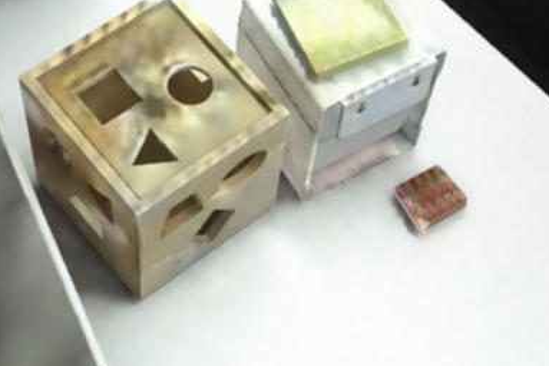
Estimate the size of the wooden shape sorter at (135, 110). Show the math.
True size ≈ 11.7 cm
Edges: (89, 142), (215, 57)
Apparent size = √((215 - 89)² + (142 - 57)²) = 152 px
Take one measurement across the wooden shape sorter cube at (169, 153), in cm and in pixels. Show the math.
True size ≈ 19.6 cm
Edges: (85, 35), (229, 238)
Apparent size = √((229 - 85)² + (238 - 35)²) = 249 px
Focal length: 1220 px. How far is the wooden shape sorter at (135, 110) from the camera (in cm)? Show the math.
Distance = focal length × true size / apparent size = 1220 × 11.7 / 152 = 93.9 cm
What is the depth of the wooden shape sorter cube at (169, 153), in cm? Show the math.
Distance = focal length × true size / apparent size = 1220 × 19.6 / 249 = 96.0 cm
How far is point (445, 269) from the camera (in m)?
0.997
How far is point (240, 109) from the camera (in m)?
0.888
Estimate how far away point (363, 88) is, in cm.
89.7
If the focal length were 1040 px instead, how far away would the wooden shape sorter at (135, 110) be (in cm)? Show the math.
Distance = focal length × true size / apparent size = 1040 × 11.7 / 152 = 80.1 cm
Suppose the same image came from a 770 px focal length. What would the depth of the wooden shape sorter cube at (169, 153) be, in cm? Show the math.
Distance = focal length × true size / apparent size = 770 × 19.6 / 249 = 60.6 cm
